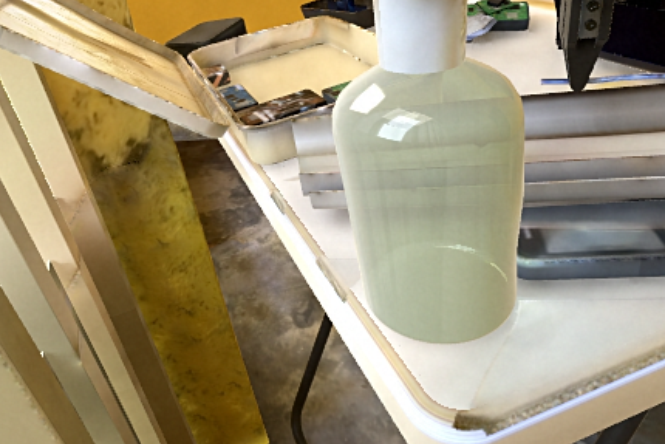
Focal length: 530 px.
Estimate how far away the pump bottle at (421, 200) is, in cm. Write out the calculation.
Physical size ≈ 7.1 cm
Edge pixels: (346, 200), (522, 200)
Size in pixels = 522 - 346 = 176 px
Distance from the camera = focal length · physical size / size in pixels = 530 · 7.1 / 176 = 21.4 cm
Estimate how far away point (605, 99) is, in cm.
34.7
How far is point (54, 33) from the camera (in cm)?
46.1
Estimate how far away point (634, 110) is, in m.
0.344
